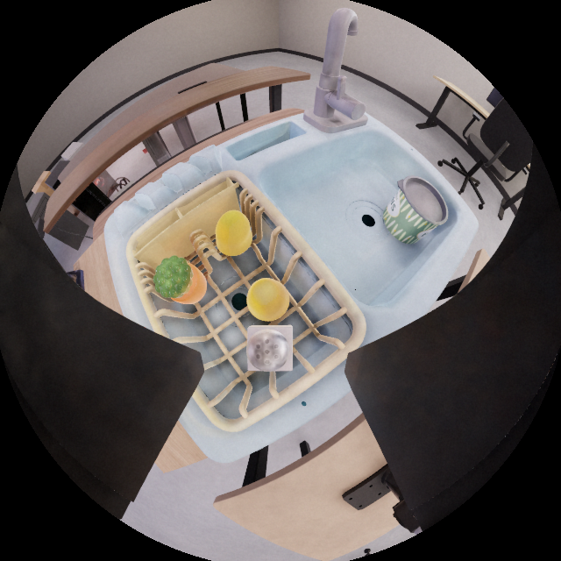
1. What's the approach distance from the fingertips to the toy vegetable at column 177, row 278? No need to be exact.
5 cm.
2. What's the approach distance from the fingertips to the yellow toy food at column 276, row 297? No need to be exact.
7 cm.
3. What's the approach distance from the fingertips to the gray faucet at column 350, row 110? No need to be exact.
11 cm.
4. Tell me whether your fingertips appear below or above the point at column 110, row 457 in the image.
Above.
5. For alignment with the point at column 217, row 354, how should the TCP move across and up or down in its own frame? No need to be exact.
6 cm left; 6 cm down.
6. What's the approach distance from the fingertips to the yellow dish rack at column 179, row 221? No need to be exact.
8 cm.
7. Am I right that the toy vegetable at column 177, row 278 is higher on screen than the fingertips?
Yes.
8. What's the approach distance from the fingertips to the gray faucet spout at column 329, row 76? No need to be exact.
10 cm.
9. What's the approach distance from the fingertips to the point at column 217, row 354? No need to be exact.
8 cm.
